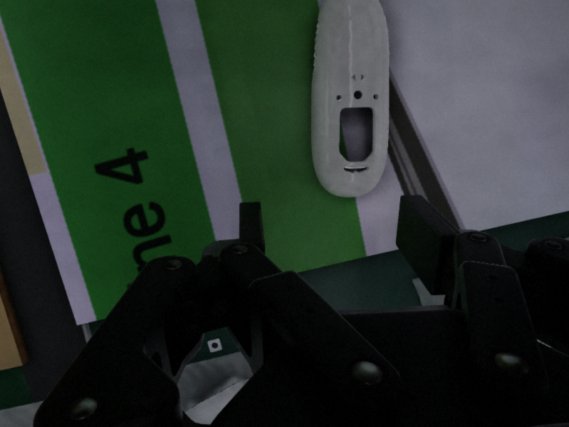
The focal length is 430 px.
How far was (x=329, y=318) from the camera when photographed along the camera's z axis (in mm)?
88

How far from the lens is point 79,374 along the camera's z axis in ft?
0.260

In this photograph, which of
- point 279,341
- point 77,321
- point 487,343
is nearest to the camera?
point 487,343

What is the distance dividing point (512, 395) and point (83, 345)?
0.701 feet

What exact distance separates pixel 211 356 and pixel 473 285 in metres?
0.171

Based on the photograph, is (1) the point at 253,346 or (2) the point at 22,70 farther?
(2) the point at 22,70

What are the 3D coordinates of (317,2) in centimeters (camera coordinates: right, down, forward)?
(1.5, -10.0, 20.3)

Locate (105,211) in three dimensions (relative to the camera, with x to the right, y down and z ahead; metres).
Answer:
(-0.089, -0.001, 0.209)

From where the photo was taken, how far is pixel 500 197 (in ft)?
0.750

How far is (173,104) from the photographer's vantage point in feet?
0.669

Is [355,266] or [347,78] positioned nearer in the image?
[347,78]

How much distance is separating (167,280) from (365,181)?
124 millimetres

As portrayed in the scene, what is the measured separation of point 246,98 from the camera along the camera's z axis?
208 mm

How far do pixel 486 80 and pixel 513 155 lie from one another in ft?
0.132

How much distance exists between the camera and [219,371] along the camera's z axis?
0.764ft

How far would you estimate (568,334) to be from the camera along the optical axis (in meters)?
0.124

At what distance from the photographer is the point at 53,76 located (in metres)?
0.195
